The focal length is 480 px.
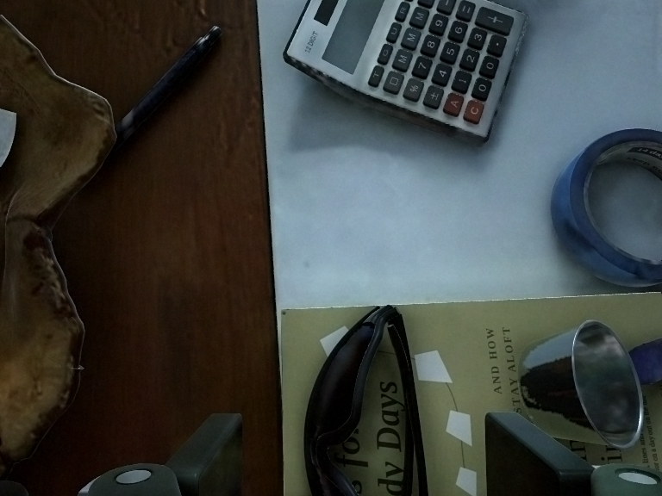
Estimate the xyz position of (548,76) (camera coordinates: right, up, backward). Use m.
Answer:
(0.151, 0.119, -0.330)

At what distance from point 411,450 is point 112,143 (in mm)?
227

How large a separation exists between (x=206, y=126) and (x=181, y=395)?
0.17 metres

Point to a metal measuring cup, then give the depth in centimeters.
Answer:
(589, 379), 24.2 centimeters

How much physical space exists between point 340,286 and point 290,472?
0.11 metres

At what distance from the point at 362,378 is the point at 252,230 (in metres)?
0.13

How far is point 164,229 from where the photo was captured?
304mm

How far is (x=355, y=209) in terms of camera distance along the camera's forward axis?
1.005 feet

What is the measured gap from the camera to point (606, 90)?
32.8 centimetres

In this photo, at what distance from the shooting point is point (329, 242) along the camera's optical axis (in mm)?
301

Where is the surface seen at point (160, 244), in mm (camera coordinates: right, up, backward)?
(-107, 2, -301)

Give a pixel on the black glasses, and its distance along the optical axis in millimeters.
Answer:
(324,407), 228 millimeters

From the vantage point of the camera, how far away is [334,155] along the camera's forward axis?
0.32 meters

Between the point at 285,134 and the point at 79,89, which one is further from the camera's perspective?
the point at 285,134

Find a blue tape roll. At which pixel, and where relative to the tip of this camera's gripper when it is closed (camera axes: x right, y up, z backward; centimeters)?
(625, 269), offset (16.1, 3.7, -15.7)

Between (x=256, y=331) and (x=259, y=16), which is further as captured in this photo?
(x=259, y=16)

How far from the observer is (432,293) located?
0.963 ft

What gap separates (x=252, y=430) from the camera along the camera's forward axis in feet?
0.90

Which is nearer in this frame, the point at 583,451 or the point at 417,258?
the point at 583,451

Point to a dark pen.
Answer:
(167,83)

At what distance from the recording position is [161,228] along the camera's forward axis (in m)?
0.30
